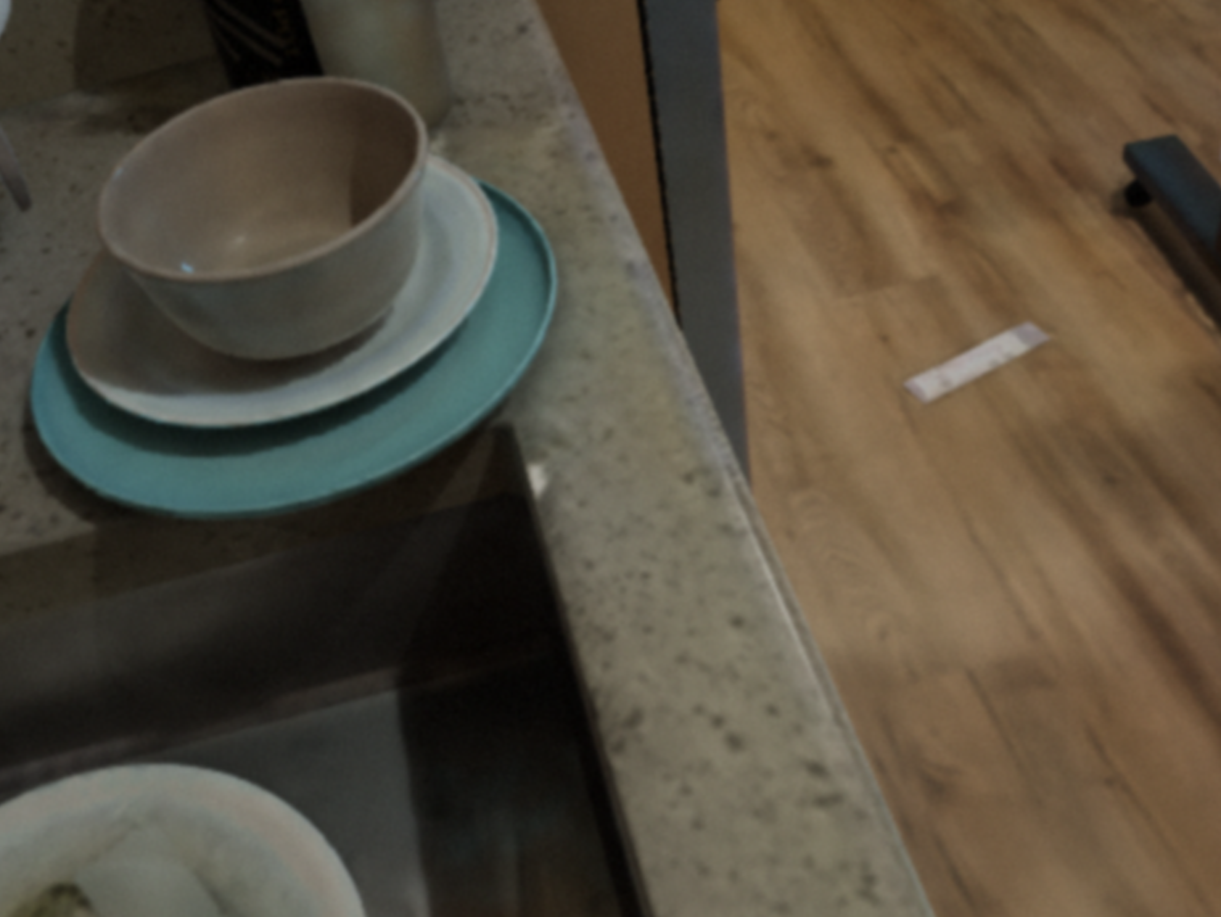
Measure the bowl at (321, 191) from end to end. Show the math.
True span ~ 15.3 cm
Edges: (95, 218), (422, 218)
Apparent span = 422 - 95 = 327 px
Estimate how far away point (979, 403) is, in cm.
178.1
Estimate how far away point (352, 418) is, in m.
0.652
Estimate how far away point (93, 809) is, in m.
0.696
